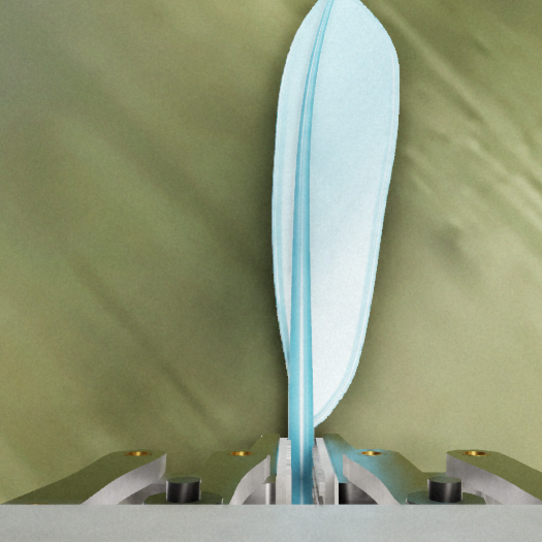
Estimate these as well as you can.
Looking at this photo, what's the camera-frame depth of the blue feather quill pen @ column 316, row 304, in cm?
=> Approximately 20.0 cm.
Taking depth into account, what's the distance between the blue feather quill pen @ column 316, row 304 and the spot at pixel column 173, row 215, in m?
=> roughly 0.058 m
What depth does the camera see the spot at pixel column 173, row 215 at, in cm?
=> 22.7 cm.
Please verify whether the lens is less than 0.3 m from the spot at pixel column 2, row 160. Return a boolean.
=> true
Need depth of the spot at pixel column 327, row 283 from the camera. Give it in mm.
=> I'd say 201 mm.
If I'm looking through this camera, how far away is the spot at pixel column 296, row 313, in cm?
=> Estimated at 19.8 cm.
